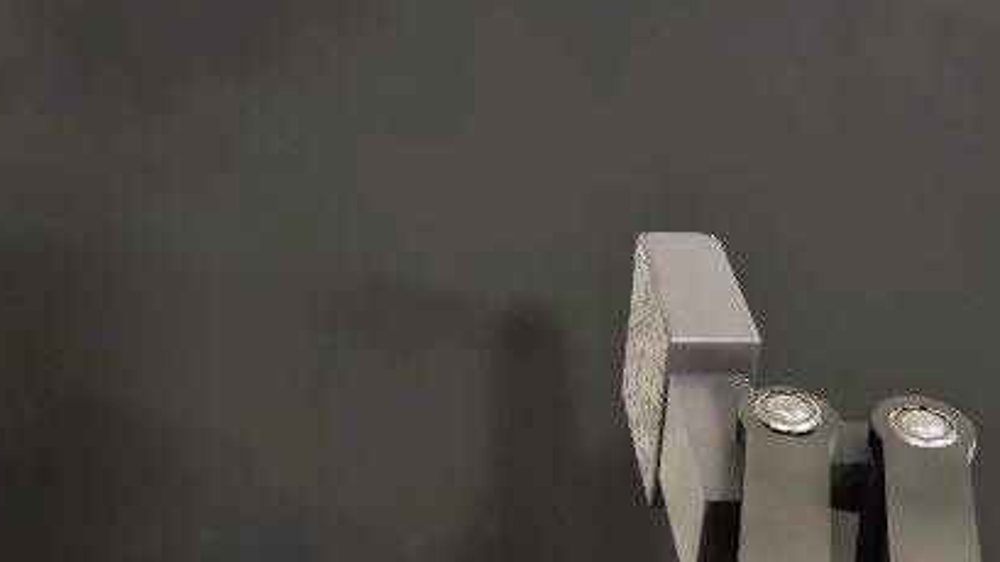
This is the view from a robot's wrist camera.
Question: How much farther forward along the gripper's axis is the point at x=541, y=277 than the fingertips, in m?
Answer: 0.043 m

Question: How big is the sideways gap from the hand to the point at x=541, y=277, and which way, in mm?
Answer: right by 29 mm

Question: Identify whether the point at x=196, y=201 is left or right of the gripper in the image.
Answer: left

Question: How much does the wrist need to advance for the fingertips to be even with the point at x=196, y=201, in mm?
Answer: 49 mm

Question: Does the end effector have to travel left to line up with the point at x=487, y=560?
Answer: no

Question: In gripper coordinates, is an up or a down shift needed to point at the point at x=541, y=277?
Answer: down

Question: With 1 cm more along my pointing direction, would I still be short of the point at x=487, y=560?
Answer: yes

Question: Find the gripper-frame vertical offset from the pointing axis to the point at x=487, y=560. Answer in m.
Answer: down by 0.050 m

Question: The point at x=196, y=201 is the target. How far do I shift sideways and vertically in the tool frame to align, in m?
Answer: left by 0.013 m and down by 0.016 m

